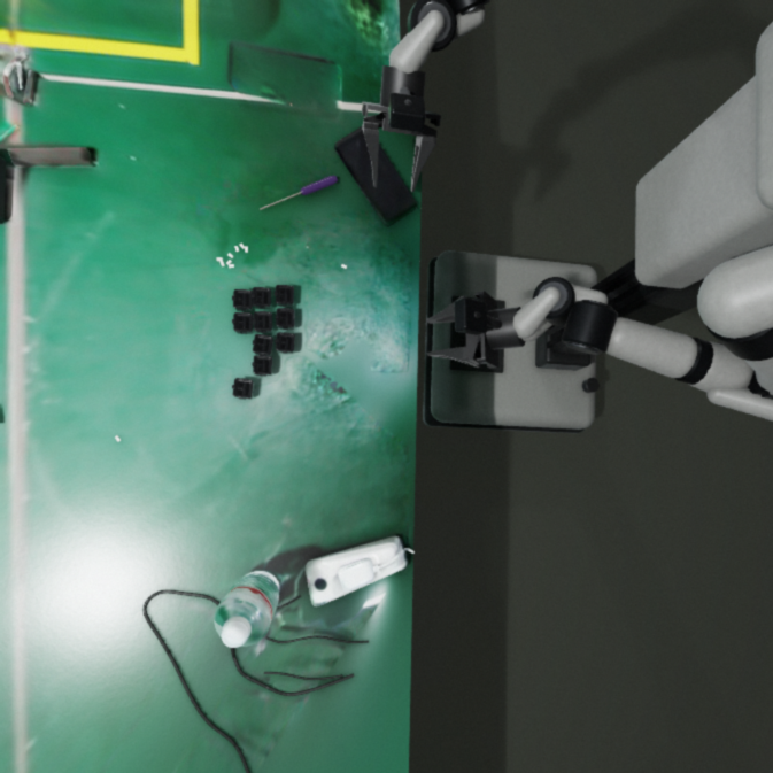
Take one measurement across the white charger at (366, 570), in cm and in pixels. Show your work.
True span ~ 9.0 cm
Opposite edges: (340, 581), (393, 561)
Span in pixels = sqrt((393 - 340)**2 + (581 - 561)**2) = 57 px
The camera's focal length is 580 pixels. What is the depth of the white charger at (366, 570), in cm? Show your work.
Depth = focal length * true span / span in pixels = 580 * 9.0 / 57 = 91.6 cm
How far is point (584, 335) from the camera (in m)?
0.77
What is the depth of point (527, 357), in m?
1.60
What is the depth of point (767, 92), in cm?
58.0
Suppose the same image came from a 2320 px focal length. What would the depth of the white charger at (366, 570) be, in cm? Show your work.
Depth = focal length * true span / span in pixels = 2320 * 9.0 / 57 = 366.3 cm
